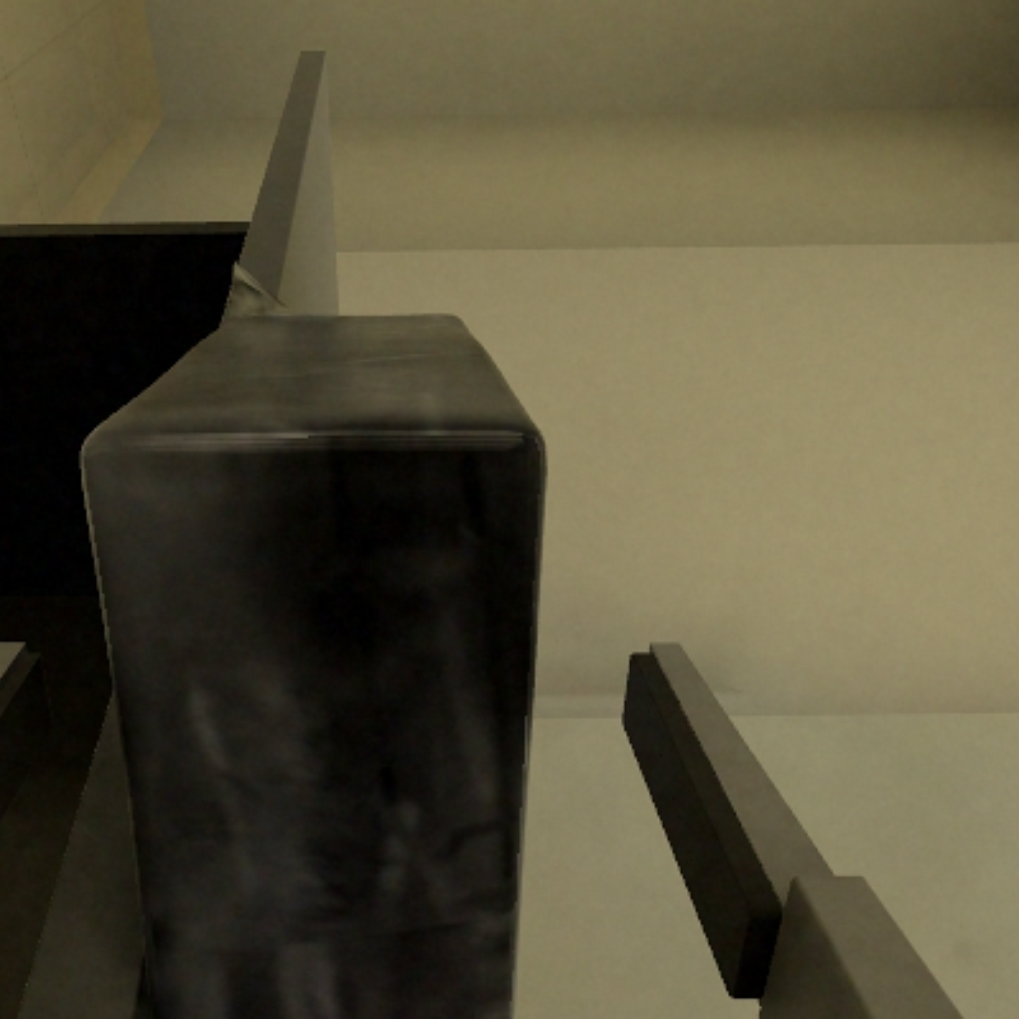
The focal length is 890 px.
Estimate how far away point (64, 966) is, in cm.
11.9
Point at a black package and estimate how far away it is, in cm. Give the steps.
Position in the image: (248, 505)
Endpoints: (106, 640), (536, 640)
Span in the image = 536 - 106 = 430 px
True span ≈ 4.8 cm
Distance from the camera = focal length × true span / span in the image = 890 × 4.8 / 430 = 9.9 cm
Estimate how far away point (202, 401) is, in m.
0.10
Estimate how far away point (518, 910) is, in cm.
11.6
